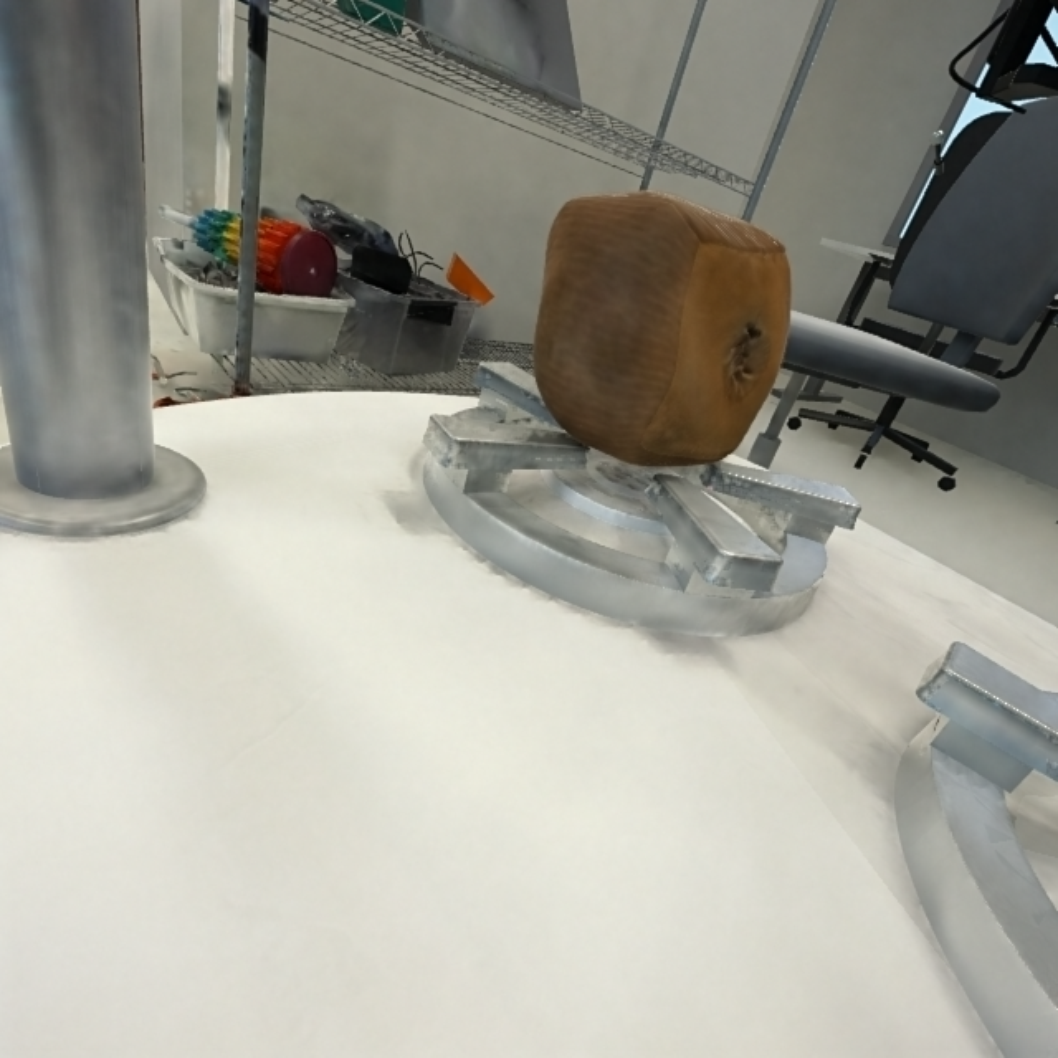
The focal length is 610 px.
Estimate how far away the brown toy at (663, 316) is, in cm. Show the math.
True span ≈ 6.7 cm
Edge pixels: (643, 467), (680, 195)
Span in the image = √((680 - 643)² + (467 - 195)²) = 275 px
Depth = focal length × true span / span in the image = 610 × 6.7 / 275 = 14.9 cm
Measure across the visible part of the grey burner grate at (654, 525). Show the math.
True span ≈ 11.3 cm
Edge pixels: (422, 439), (818, 586)
Span in the image = √((818 - 422)² + (586 - 439)²) = 422 px
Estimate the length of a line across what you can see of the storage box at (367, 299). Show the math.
True span ≈ 27.6 cm
Edge pixels: (341, 353), (394, 245)
Span in the image = √((394 - 341)² + (353 - 245)²) = 120 px
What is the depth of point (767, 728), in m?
0.126
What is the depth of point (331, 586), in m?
0.129
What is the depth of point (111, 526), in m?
0.123
